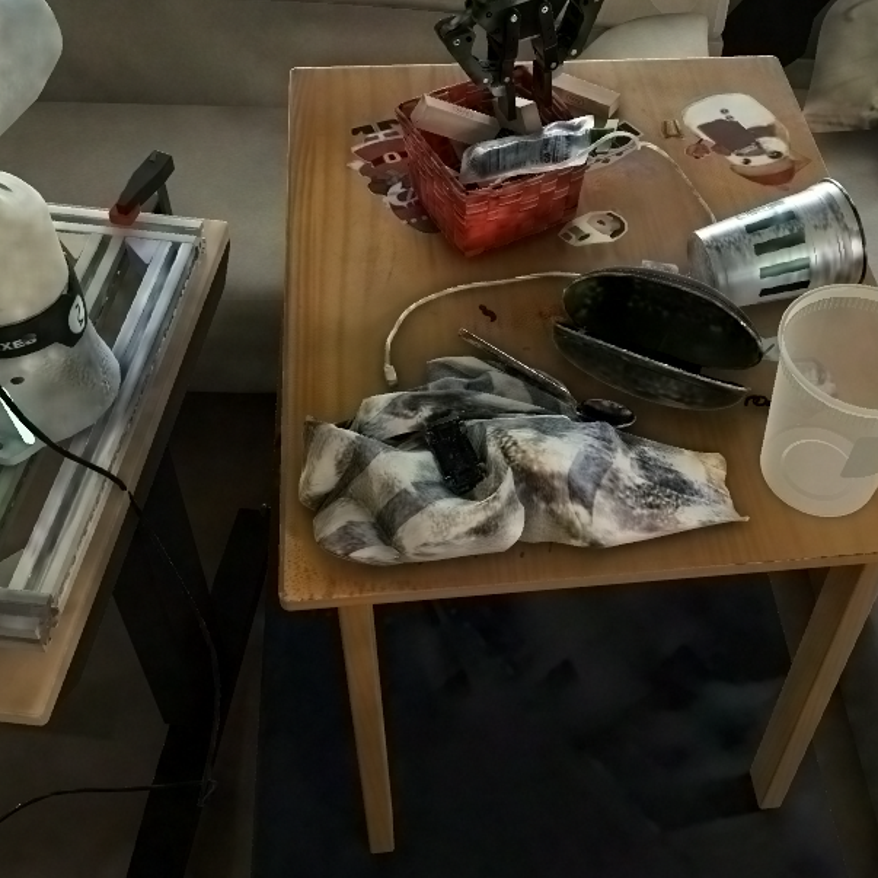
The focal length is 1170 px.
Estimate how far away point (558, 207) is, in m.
1.01
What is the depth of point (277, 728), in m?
1.28
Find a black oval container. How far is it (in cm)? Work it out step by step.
Pixel: (666, 353)
Endpoints: (562, 300), (748, 368)
Span in pixels = √((748 - 562)² + (368 - 300)²) = 198 px
Real span ≈ 15.7 cm
Depth = focal length × real span / span in pixels = 1170 × 15.7 / 198 = 92.8 cm
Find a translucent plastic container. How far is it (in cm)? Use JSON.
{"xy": [845, 370], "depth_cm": 86.2}
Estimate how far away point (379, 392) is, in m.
0.90
